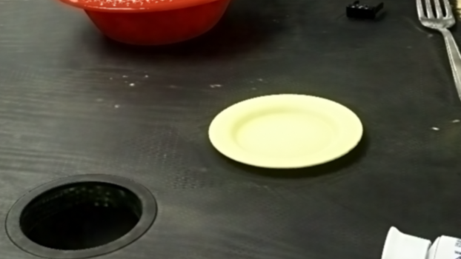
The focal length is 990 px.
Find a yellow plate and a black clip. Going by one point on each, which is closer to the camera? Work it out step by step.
Yellow plate: at (242, 132), depth: about 64.1 cm
Black clip: at (369, 12), depth: about 78.8 cm
Comparison: 64.1 < 78.8
Closer: yellow plate
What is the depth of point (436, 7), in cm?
78.2
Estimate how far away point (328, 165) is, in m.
0.60
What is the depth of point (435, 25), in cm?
75.9
